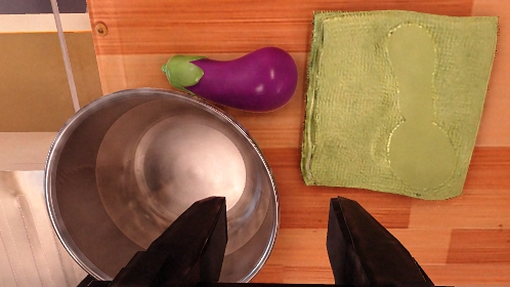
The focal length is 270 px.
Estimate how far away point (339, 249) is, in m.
0.09
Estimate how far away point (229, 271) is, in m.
0.16
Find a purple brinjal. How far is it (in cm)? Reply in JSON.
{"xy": [272, 72], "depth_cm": 14.3}
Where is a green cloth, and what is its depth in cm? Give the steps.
Pixel: (366, 84)
Endpoints: (390, 193), (406, 10)
Apparent size = √((406 - 390)² + (193 - 10)²) = 184 px
Real size ≈ 10.7 cm
Depth = focal length · real size / apparent size = 270 · 10.7 / 184 = 15.7 cm
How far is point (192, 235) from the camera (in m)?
0.08
